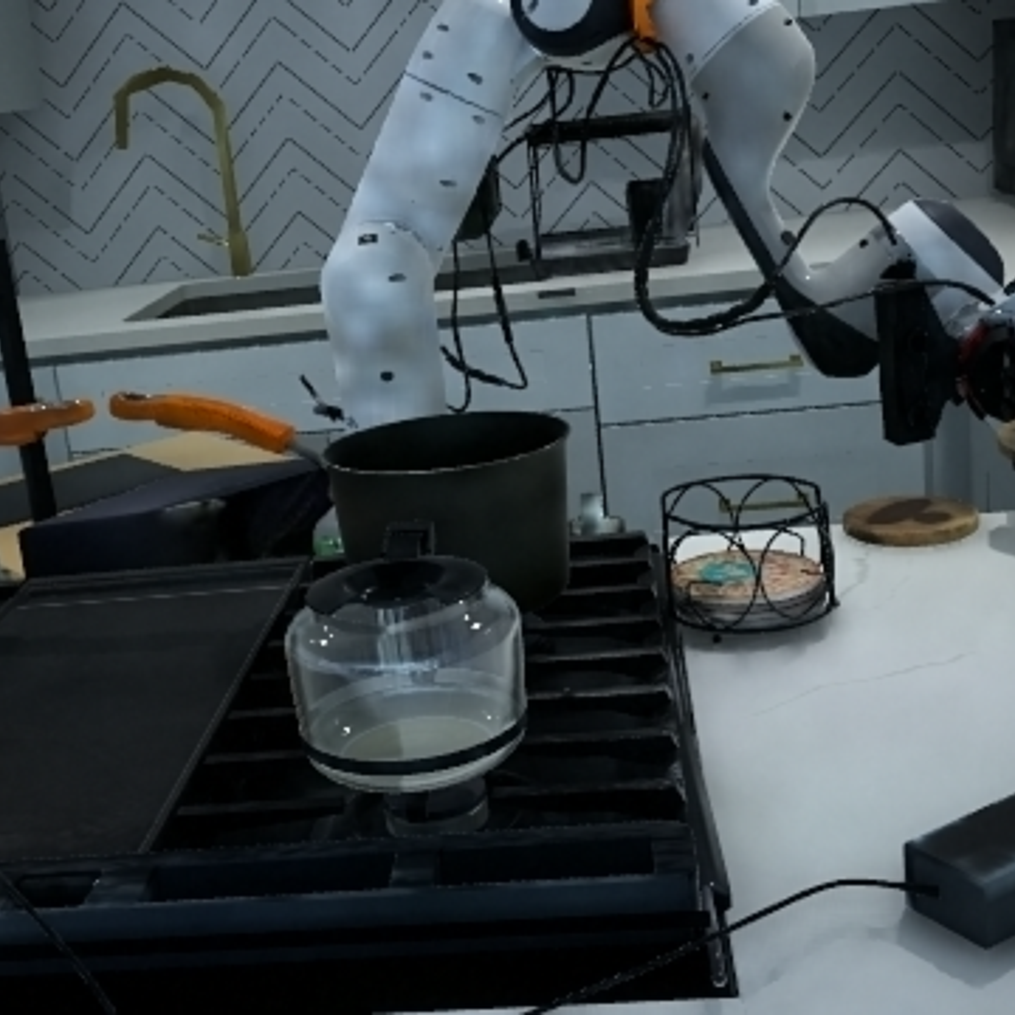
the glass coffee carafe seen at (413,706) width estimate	11.8cm
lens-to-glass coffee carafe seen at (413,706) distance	76.1cm
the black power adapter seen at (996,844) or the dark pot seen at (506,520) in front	the black power adapter
